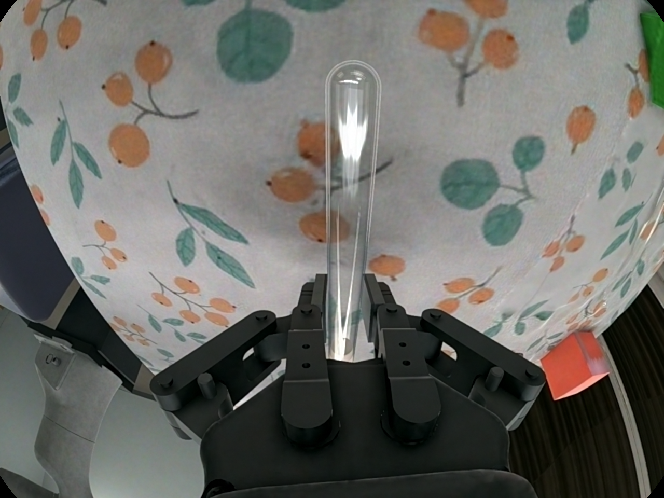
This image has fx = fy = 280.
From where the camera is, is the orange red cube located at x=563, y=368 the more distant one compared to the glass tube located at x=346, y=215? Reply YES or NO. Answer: YES
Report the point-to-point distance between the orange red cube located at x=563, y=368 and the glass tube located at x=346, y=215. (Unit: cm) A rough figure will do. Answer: 37
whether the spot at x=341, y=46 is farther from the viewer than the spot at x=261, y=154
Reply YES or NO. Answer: NO
